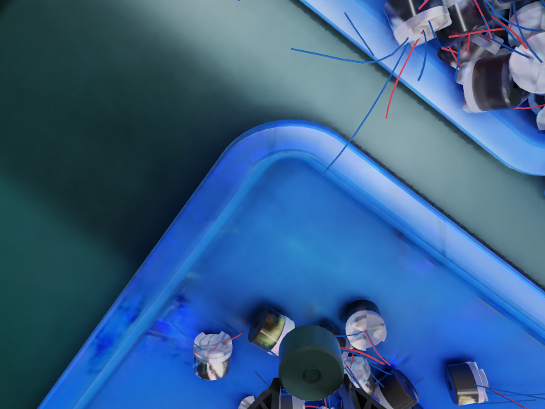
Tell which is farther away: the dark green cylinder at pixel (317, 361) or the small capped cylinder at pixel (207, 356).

The small capped cylinder

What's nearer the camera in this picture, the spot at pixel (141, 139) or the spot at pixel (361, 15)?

The spot at pixel (361, 15)

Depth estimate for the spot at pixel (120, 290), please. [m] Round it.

Approximately 0.24 m

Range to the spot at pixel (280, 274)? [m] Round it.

Approximately 0.24 m

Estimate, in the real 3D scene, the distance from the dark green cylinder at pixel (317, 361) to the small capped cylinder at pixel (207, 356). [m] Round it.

Approximately 0.11 m

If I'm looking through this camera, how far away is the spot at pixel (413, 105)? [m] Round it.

Approximately 0.21 m

